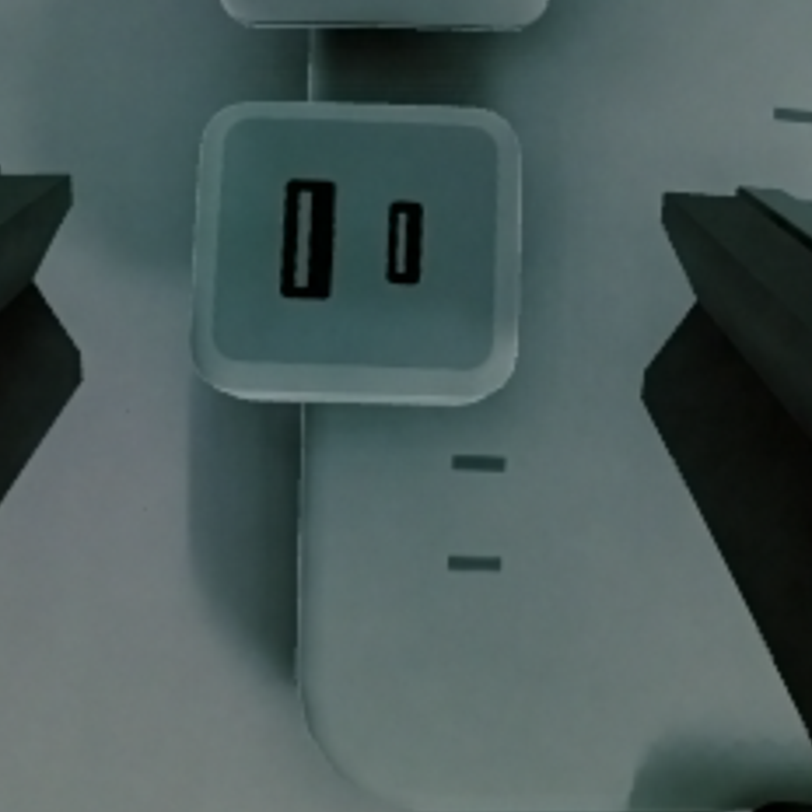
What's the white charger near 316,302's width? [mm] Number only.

34

